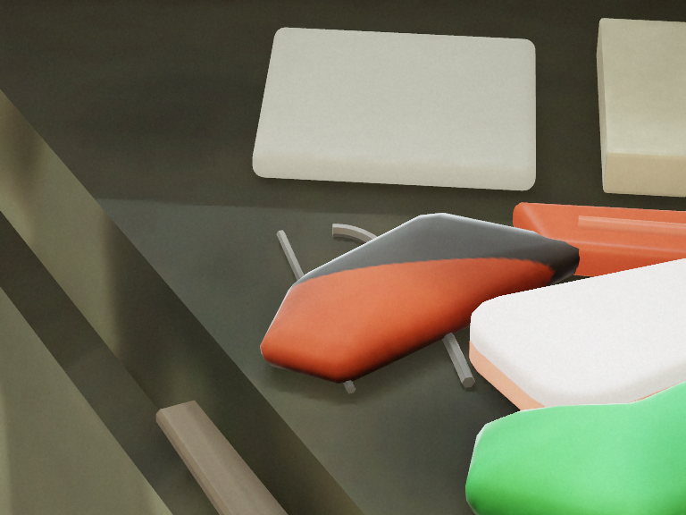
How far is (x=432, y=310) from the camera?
537 mm

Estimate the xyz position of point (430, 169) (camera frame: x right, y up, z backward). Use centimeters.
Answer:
(2.1, 2.1, -59.3)

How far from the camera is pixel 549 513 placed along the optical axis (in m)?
0.48

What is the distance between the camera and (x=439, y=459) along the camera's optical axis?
50.8 centimetres

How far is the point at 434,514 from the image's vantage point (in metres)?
0.49

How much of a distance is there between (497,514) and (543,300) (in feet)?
0.22

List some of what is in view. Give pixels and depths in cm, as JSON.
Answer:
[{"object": "orange gray toy", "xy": [326, 335], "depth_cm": 52.7}]

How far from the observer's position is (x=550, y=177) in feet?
1.98

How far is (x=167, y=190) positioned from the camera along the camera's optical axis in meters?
0.59

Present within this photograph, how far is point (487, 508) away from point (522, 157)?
5.25 inches

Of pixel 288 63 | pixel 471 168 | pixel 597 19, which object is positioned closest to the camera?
pixel 471 168

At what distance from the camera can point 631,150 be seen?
1.935 ft

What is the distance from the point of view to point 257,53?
65.2 centimetres

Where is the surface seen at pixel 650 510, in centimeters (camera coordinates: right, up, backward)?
(5.9, -4.9, -47.3)

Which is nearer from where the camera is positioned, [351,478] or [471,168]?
[351,478]

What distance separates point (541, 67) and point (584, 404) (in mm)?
161

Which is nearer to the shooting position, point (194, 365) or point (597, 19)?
point (194, 365)

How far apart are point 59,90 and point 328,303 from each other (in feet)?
0.43
